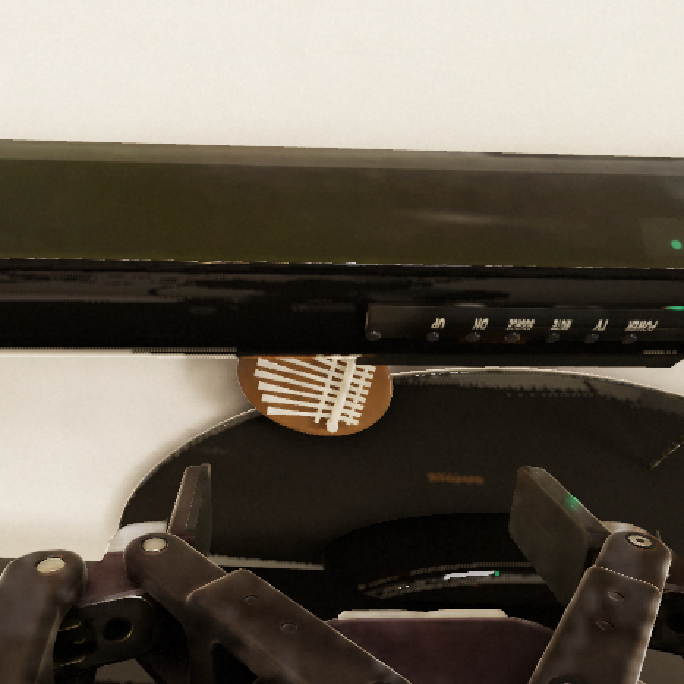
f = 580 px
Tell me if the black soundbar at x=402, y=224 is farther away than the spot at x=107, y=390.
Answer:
No
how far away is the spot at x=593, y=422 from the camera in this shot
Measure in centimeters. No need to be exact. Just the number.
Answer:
29
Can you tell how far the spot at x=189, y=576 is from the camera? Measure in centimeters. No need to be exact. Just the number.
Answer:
10
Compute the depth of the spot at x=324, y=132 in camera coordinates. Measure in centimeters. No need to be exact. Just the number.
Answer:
25
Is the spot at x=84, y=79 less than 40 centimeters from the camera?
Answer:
Yes
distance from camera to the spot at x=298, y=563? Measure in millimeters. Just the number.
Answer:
294
